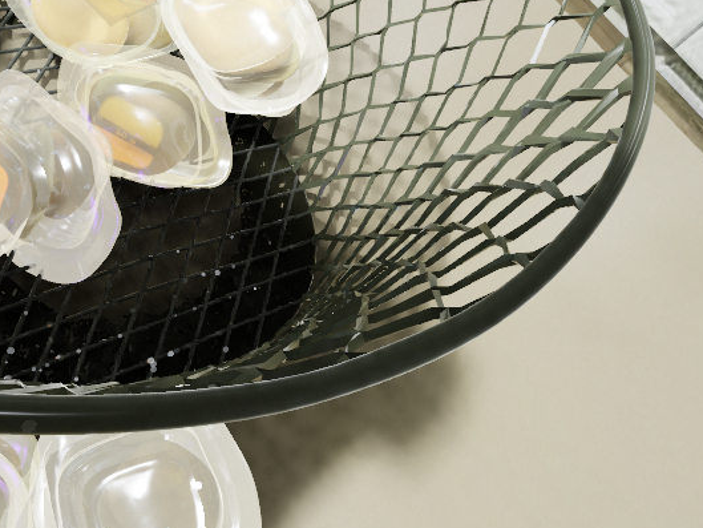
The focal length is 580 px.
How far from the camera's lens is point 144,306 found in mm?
156

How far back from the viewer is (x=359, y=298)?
10.5cm

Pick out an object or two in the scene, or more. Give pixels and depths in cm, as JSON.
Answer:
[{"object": "small clear plastic package", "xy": [56, 166], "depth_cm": 12.5}]

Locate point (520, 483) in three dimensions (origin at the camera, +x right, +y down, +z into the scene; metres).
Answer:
(0.051, 0.067, 0.182)

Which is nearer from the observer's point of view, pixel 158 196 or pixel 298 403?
pixel 298 403

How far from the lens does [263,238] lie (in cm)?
17.6

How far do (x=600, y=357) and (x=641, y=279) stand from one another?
0.046m

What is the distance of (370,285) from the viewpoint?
0.114 meters

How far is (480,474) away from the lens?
0.178 meters

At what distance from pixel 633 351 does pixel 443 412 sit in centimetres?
8.9

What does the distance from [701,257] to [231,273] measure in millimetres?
210

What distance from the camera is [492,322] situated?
0.202 feet

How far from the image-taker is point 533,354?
205 millimetres

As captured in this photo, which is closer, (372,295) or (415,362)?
(415,362)

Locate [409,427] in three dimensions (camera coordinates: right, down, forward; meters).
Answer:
(0.017, 0.049, 0.174)

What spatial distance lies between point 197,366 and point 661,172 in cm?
23.3

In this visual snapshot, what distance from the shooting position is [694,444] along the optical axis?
0.218 meters

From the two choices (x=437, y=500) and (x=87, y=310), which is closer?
(x=87, y=310)
